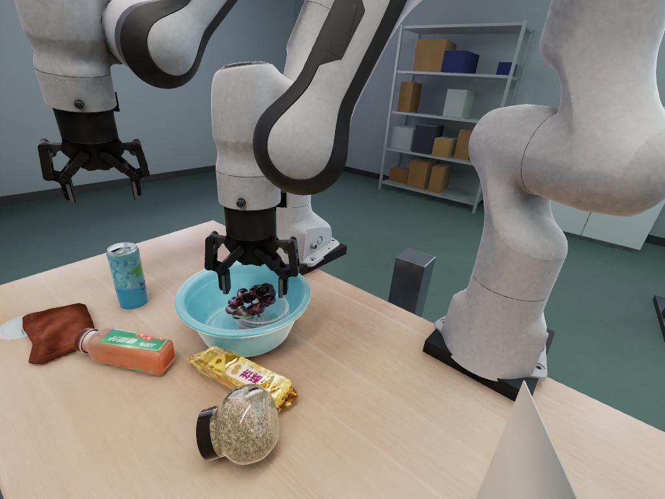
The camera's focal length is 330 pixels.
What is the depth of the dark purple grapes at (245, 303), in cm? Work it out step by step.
Actual size ≈ 7.8 cm
Edges: (225, 309), (274, 297)
Size in the image = √((274 − 225)² + (309 − 297)²) = 50 px
Distance from the camera = focal length × actual size / size in the image = 330 × 7.8 / 50 = 51.5 cm
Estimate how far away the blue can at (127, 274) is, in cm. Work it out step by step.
Actual size ≈ 12.8 cm
Edges: (120, 243), (136, 308)
Size in the image = √((136 − 120)² + (308 − 243)²) = 67 px
Distance from the camera = focal length × actual size / size in the image = 330 × 12.8 / 67 = 63.0 cm
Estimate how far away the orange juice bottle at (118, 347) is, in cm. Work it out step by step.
Actual size ≈ 14.0 cm
Edges: (83, 340), (174, 359)
Size in the image = √((174 − 83)² + (359 − 340)²) = 93 px
Distance from the camera = focal length × actual size / size in the image = 330 × 14.0 / 93 = 49.7 cm
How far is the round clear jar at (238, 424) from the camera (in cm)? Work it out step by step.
Actual size ≈ 8.0 cm
Edges: (209, 429), (278, 419)
Size in the image = √((278 − 209)² + (429 − 419)²) = 70 px
Distance from the camera = focal length × actual size / size in the image = 330 × 8.0 / 70 = 37.7 cm
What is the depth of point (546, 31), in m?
0.378
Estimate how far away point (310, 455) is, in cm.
41.3
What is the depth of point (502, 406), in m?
0.500
